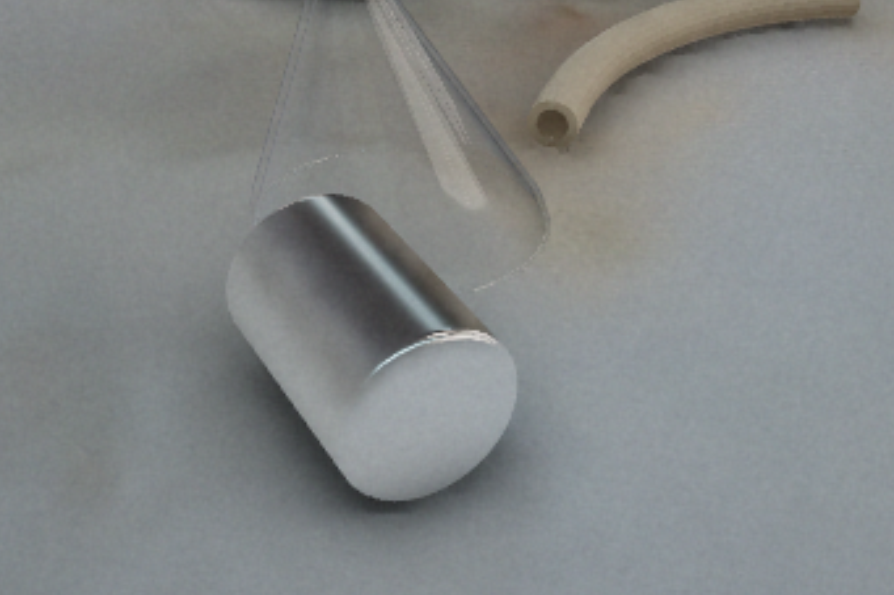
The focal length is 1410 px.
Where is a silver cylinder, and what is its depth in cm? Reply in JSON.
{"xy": [444, 410], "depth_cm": 13.2}
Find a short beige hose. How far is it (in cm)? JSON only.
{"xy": [549, 129], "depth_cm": 20.7}
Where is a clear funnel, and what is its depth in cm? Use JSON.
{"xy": [399, 114], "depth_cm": 15.8}
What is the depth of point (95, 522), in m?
0.130
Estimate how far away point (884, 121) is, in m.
0.223
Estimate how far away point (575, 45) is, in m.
0.238
